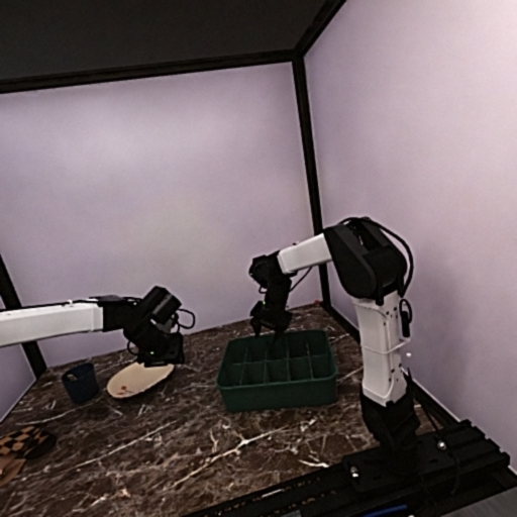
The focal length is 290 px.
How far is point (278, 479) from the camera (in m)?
0.56
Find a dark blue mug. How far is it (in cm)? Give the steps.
Position in the image: (91, 387)
Edge pixels: (74, 366), (90, 399)
Size in pixels = √((90 - 74)² + (399 - 366)²) = 37 px
Actual size ≈ 12.0 cm
Depth = focal length · actual size / size in pixels = 290 · 12.0 / 37 = 94.1 cm
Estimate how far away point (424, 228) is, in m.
0.62
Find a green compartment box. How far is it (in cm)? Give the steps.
Position in the image: (250, 380)
Edge pixels: (217, 375), (337, 365)
Size in pixels = √((337 - 217)² + (375 - 365)²) = 120 px
Actual size ≈ 31.5 cm
Depth = focal length · actual size / size in pixels = 290 · 31.5 / 120 = 76.1 cm
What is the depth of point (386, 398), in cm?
48.1
